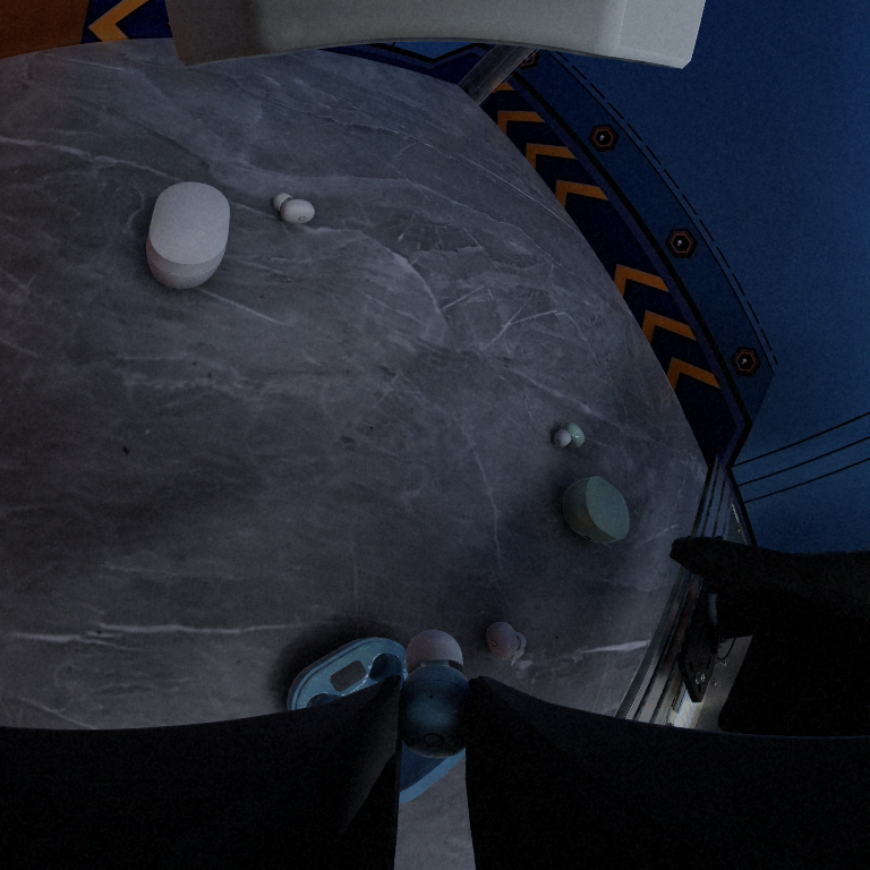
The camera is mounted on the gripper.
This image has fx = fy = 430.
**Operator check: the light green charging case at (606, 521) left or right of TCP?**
The light green charging case at (606, 521)? right.

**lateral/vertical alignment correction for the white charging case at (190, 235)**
You'd go 11.2 centimeters left and 15.3 centimeters up.

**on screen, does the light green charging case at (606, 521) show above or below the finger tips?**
In the picture, the light green charging case at (606, 521) is above the finger tips.

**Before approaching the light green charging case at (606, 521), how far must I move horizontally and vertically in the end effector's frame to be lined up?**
Shift 11.8 centimeters right and 1.2 centimeters up.

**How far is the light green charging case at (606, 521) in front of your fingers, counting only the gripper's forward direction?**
The light green charging case at (606, 521): 19.9 centimeters.

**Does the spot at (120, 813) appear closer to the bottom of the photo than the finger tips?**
Yes.

